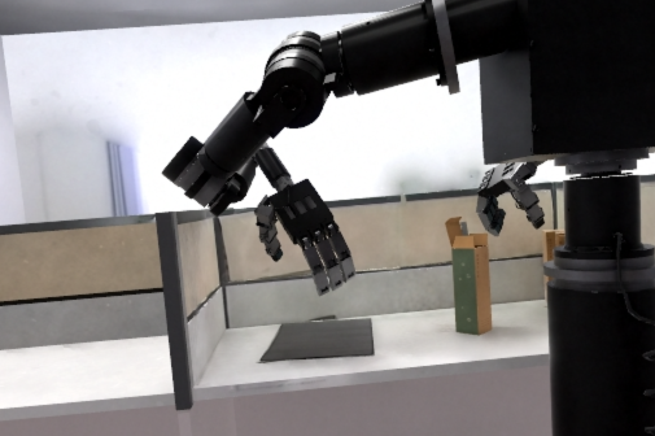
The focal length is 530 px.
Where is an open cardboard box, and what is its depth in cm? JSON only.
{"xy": [477, 317], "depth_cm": 126.6}
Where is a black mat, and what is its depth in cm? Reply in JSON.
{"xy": [327, 332], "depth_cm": 138.8}
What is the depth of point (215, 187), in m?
1.011
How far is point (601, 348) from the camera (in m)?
0.742
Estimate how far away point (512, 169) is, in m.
1.300
